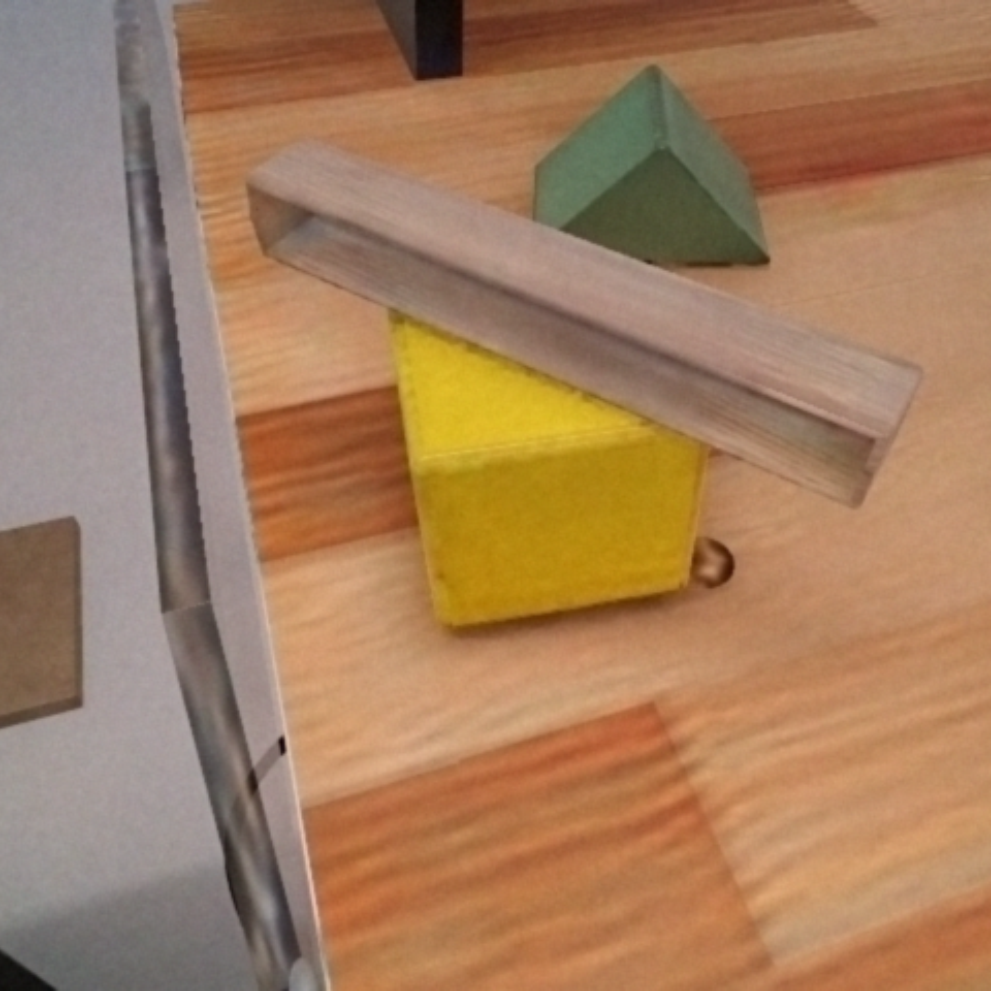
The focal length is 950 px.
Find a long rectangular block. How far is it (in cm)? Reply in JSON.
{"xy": [312, 217], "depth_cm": 11.1}
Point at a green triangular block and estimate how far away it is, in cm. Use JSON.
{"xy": [649, 209], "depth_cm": 15.2}
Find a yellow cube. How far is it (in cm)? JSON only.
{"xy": [515, 465], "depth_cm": 9.0}
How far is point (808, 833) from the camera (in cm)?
9.5
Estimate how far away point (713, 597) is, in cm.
11.4
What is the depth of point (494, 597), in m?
0.105
